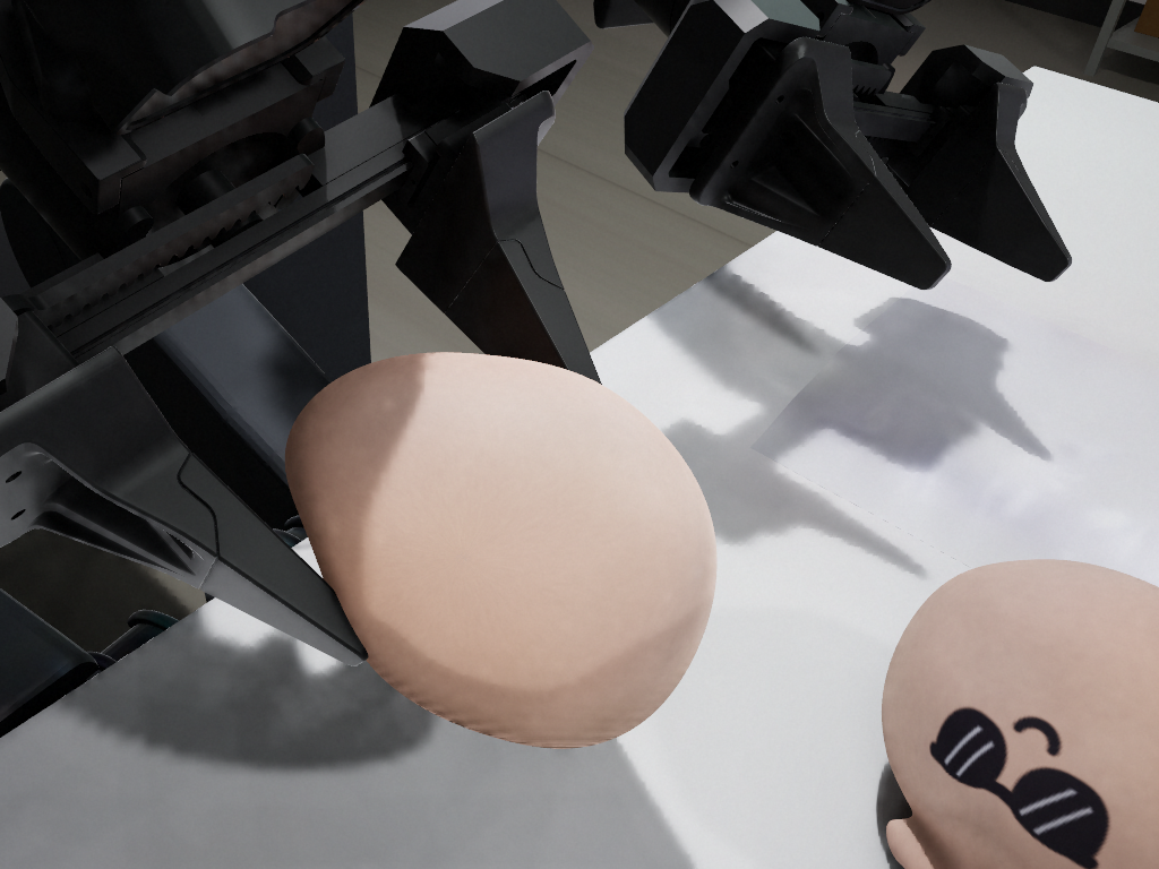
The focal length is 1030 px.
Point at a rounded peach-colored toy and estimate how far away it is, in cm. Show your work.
Position in the image: (560, 521)
Edge pixels: (418, 353), (617, 736)
Apparent size = sqrt((617 - 418)**2 + (736 - 353)**2) = 432 px
True size ~ 8.6 cm
Distance = focal length * true size / apparent size = 1030 * 8.6 / 432 = 20.5 cm
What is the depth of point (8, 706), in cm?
48.9
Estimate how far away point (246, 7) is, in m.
0.15
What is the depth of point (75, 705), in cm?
27.4
